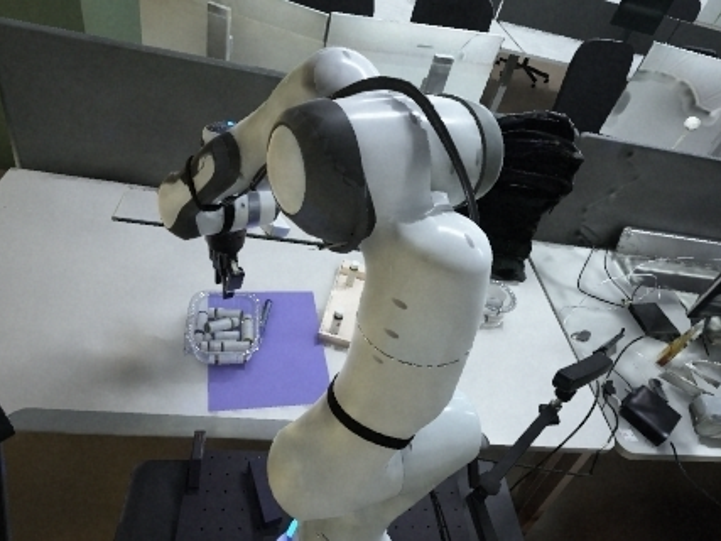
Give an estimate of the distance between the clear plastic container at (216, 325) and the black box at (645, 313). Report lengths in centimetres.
126.6cm
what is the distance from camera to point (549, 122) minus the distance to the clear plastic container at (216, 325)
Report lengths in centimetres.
25.0cm
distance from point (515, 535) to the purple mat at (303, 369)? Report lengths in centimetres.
53.2cm
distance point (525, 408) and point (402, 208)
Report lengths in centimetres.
93.3cm
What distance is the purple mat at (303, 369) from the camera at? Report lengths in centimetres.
109.1cm
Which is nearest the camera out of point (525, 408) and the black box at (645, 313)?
point (525, 408)
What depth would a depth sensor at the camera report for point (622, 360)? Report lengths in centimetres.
134.7cm
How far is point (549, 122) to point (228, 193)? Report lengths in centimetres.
101.6cm
